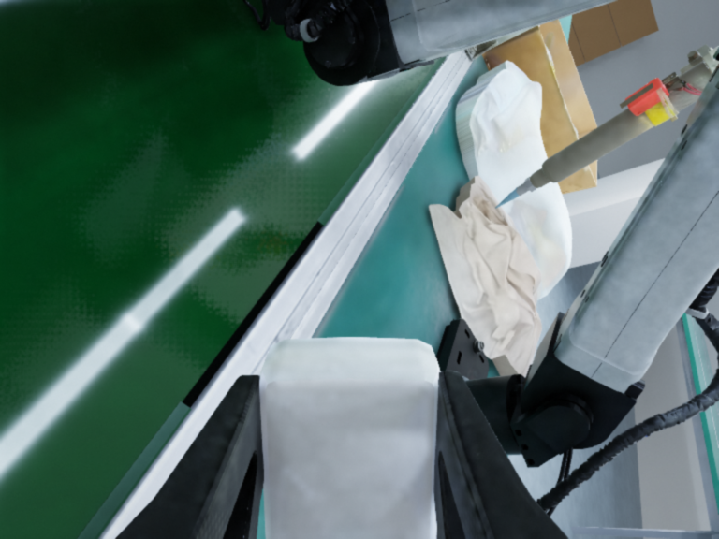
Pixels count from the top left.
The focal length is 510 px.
Question: Would the hanging dispenser located at <659, 102> be farther from the viewpoint than the surface at <413, 482>?
Answer: Yes

Question: The beige cloth rag located at <500, 287> from the hanging dispenser located at <659, 102>, distance (centimeters)? Digits only.
Answer: 22.4

Question: distance from camera to the beige cloth rag located at <500, 287> (centimeters)? Digits only.
Answer: 55.1

